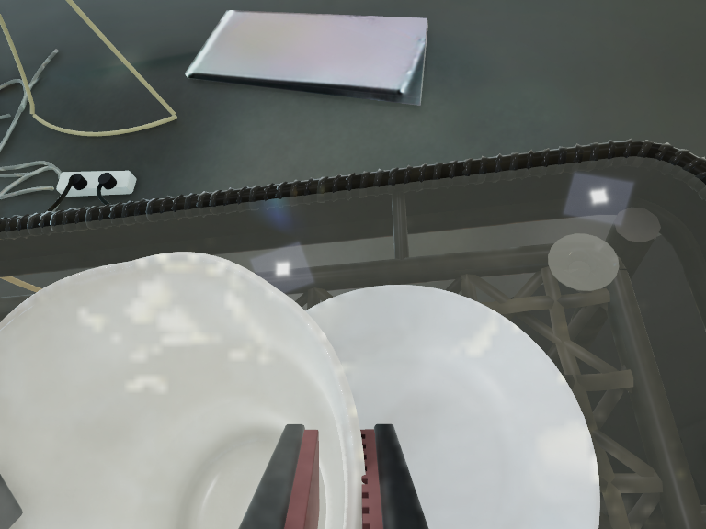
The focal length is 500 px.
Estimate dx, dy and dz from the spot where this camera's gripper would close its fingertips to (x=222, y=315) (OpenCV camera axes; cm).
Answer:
(-3.2, -3.1, 2.8)

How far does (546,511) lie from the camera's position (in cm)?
18.7

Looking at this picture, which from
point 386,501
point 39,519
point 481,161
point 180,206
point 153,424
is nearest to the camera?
point 386,501

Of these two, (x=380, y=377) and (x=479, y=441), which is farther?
(x=380, y=377)

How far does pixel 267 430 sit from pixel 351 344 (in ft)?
0.217

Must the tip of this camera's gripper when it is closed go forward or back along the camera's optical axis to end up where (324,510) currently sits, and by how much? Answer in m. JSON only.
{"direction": "forward", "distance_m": 0.060}

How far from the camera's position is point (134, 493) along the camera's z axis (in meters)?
0.157

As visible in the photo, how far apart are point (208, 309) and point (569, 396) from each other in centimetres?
14.6

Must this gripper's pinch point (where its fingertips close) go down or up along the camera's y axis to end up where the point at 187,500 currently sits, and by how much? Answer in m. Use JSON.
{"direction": "down", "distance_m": 0.038}

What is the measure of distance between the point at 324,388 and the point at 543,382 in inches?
5.14

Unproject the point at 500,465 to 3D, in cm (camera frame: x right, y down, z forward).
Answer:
(5.9, 8.1, 20.2)

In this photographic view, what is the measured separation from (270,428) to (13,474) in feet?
0.251

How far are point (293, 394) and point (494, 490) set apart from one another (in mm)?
104

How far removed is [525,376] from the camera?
0.689ft

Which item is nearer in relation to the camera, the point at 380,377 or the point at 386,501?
the point at 386,501

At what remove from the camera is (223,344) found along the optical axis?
0.148 metres

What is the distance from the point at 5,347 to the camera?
12.4 centimetres

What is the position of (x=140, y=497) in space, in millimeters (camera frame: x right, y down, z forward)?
(-67, 73, 159)

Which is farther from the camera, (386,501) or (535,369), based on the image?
(535,369)

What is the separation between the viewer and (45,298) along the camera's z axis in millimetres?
124

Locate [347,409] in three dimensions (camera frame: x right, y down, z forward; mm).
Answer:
(-1, 27, 94)

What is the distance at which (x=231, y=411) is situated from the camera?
0.167 meters

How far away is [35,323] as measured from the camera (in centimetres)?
12.6

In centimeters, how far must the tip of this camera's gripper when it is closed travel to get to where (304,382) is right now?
3.5

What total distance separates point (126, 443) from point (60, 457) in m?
0.018

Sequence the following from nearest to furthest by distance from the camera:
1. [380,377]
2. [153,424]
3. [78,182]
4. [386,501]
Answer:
[386,501], [153,424], [380,377], [78,182]

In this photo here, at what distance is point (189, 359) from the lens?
0.153 m
